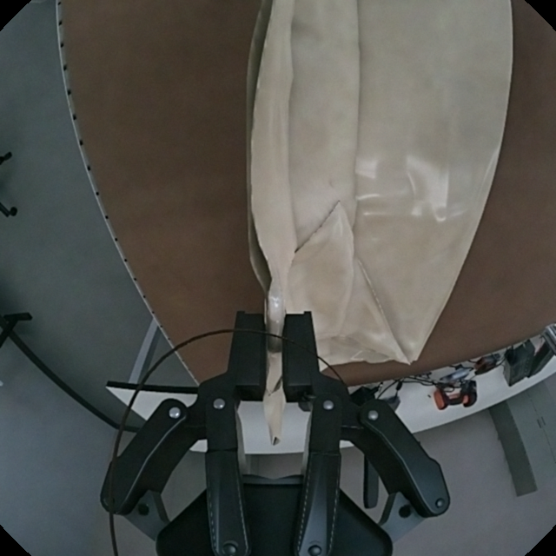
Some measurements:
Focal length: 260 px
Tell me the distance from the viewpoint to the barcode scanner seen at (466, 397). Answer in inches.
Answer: 26.2 inches.
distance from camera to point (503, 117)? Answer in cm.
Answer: 20.1 centimetres.
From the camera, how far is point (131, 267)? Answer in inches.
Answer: 14.5 inches.
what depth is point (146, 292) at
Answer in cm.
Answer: 40.2 centimetres.
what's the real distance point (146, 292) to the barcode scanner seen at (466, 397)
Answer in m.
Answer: 1.018 metres.
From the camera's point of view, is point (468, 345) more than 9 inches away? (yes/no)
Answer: Yes.
